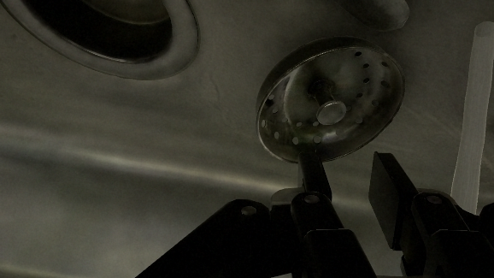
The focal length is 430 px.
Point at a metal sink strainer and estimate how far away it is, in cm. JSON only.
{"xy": [304, 75], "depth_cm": 21.8}
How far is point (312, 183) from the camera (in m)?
0.14
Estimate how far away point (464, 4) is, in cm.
18.3
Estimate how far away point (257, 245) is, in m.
0.12
